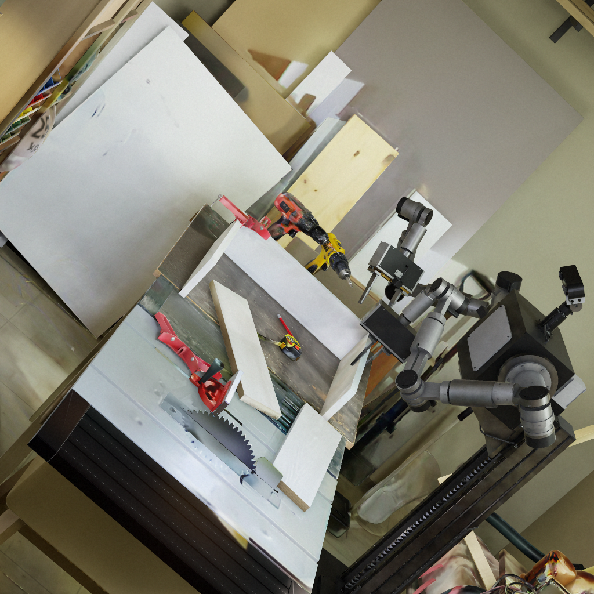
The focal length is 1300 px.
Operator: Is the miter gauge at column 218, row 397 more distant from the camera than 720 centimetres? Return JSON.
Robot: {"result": false}
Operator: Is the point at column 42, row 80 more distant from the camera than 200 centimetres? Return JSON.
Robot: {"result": true}
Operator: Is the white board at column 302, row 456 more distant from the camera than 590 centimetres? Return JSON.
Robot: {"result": false}
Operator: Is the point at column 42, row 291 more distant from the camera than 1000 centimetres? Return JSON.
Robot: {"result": false}
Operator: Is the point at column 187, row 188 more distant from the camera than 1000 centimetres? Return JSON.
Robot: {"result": false}
